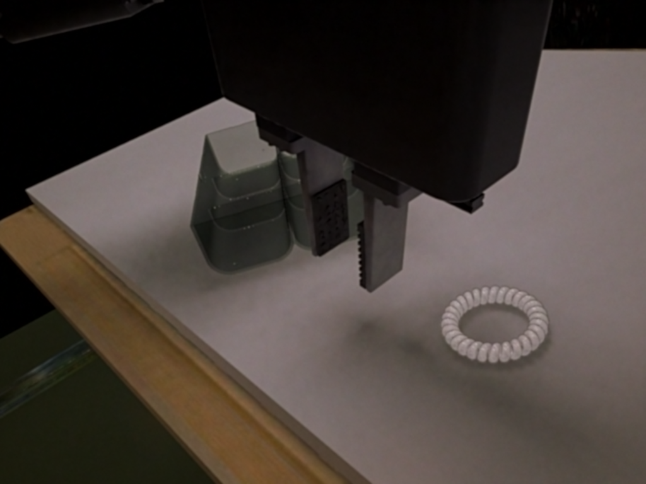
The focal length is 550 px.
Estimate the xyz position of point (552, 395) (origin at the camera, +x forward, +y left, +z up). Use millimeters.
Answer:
(232, -98, -65)

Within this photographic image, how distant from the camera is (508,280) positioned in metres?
0.301

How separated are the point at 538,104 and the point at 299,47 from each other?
357mm

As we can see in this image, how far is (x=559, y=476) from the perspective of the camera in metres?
0.202

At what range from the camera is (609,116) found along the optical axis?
43.4 cm

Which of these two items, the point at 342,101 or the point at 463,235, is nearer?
the point at 342,101

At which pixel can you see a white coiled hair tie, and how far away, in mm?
[523, 304], 271 mm

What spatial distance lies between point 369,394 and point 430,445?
0.040 meters

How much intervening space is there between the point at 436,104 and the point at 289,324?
18.5cm

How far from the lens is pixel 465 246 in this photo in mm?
337

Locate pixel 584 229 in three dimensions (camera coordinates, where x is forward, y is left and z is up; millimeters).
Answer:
(322, -154, 8)

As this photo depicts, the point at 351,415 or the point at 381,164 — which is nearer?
the point at 381,164

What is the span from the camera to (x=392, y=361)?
0.272 meters

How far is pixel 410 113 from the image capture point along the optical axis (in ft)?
0.568

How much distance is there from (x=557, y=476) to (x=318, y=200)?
0.152 metres

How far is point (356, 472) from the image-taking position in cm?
22.6

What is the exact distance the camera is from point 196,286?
37.6 cm

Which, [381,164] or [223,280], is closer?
[381,164]
